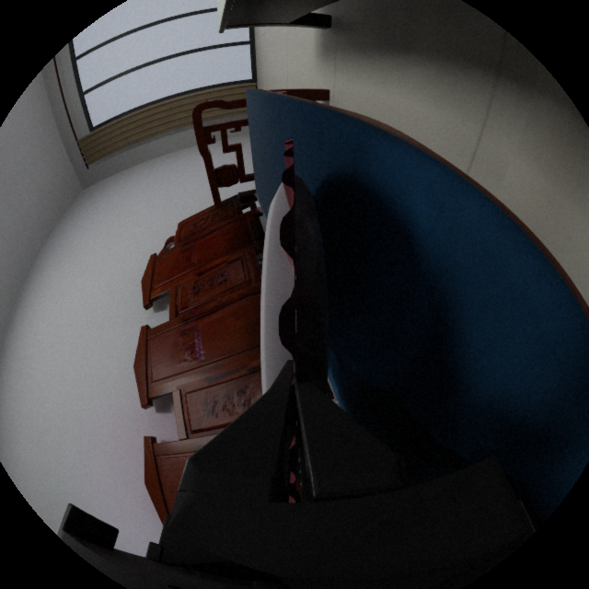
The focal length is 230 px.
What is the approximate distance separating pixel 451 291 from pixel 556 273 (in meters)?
0.079

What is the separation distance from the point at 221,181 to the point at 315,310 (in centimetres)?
118.3

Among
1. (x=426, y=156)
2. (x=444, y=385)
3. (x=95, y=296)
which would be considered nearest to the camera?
(x=426, y=156)

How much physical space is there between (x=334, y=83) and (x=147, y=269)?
1.291 m

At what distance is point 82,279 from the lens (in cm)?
109.7

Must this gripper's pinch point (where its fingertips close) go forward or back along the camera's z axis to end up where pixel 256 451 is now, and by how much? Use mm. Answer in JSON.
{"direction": "back", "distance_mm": 69}

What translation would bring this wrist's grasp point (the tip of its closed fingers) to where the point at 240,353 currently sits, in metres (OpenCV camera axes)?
(-0.165, 0.145, 0.575)

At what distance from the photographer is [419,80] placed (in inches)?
15.16

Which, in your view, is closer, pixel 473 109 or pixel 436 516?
pixel 436 516

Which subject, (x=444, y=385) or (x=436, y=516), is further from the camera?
(x=444, y=385)

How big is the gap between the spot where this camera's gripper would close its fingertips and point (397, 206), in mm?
155

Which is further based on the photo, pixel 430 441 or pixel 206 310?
pixel 206 310

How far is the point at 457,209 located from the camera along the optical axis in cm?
11.6

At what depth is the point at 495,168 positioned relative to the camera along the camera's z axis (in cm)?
32.1

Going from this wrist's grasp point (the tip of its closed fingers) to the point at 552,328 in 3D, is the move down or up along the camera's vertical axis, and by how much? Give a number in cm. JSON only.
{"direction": "up", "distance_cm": 2.0}

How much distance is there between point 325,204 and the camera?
1.069 ft

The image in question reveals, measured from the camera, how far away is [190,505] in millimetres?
27

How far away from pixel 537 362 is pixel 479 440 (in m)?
0.087

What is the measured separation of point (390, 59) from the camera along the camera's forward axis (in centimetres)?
42.0

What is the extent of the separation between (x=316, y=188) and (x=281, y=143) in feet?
0.713

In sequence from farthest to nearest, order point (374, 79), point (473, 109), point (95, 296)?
point (95, 296), point (374, 79), point (473, 109)

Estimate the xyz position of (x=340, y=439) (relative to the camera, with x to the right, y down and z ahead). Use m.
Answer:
(0.011, 0.033, 0.046)

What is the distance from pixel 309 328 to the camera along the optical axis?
0.391 feet

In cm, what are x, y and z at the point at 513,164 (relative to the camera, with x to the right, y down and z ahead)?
(45.1, -26.8, 27.1)

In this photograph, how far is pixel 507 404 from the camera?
92 millimetres

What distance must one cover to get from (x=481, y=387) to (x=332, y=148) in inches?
11.45

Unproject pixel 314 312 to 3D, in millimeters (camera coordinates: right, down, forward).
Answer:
(11, 10, 124)
